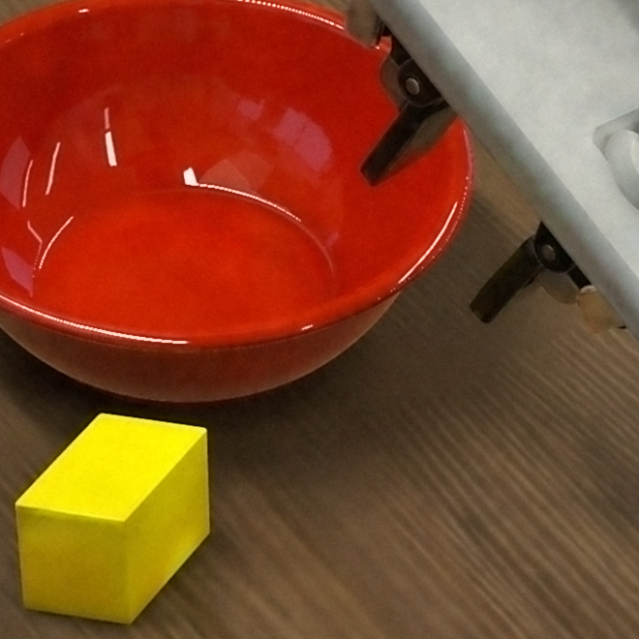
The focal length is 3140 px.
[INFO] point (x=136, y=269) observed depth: 90.2 cm
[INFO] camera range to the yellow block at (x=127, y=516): 78.0 cm
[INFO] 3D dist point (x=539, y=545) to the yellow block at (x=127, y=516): 11.7 cm
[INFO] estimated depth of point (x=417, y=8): 60.1 cm
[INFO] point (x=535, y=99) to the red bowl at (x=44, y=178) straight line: 34.1 cm
